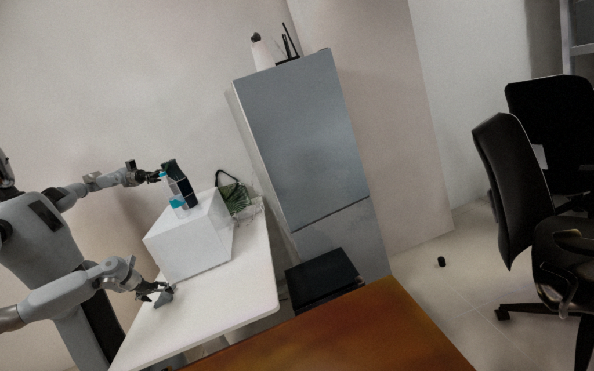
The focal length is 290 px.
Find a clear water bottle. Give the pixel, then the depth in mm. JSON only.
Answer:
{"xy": [178, 209], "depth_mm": 1299}

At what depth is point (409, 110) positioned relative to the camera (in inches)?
72.81

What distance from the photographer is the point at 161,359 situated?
93.5cm

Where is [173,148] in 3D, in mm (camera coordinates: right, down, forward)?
(-833, -253, 1933)

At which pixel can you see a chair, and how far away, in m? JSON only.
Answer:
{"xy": [532, 224], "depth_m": 1.363}

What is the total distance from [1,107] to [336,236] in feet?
7.023

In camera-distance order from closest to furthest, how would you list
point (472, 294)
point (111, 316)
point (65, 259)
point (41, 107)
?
point (65, 259)
point (111, 316)
point (472, 294)
point (41, 107)

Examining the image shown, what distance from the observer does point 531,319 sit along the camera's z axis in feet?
4.471

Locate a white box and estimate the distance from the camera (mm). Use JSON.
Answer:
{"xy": [192, 235], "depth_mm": 1281}

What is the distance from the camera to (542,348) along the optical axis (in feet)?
4.056

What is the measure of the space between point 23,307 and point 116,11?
1638 millimetres

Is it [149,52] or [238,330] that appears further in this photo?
[238,330]

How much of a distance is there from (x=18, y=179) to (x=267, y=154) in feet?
5.636

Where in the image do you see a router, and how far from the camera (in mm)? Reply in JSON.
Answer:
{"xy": [288, 47], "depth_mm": 1702}

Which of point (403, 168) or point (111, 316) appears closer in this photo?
point (111, 316)

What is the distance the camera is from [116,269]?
38.46 inches

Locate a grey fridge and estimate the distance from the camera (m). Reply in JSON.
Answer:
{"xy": [304, 116], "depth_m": 1.389}

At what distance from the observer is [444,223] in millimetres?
2121

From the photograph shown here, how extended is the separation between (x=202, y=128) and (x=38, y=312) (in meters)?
1.322

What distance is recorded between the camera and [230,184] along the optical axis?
202.1 centimetres

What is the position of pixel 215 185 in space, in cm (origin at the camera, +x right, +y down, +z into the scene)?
(-57.3, -0.2, 201.1)

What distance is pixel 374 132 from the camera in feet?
6.076
